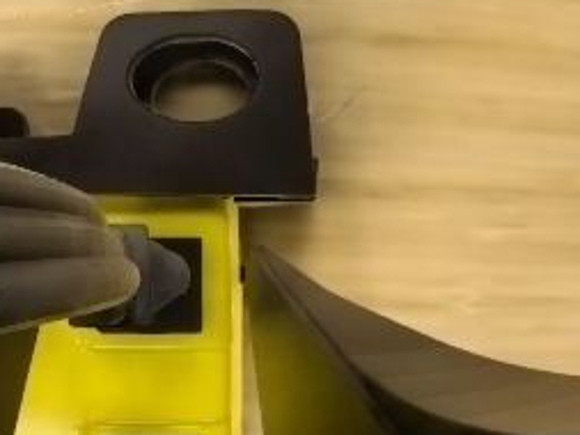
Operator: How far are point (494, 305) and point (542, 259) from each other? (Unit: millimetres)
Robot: Roughly 24 millimetres
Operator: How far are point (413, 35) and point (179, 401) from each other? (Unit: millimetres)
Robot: Roughly 143 millimetres
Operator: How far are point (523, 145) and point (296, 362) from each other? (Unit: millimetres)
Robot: Roughly 155 millimetres
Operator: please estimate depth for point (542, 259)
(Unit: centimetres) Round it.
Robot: Roughly 19 centimetres
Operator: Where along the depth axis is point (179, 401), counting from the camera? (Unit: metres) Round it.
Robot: Roughly 0.15 metres
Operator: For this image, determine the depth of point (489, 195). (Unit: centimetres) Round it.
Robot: Roughly 19 centimetres
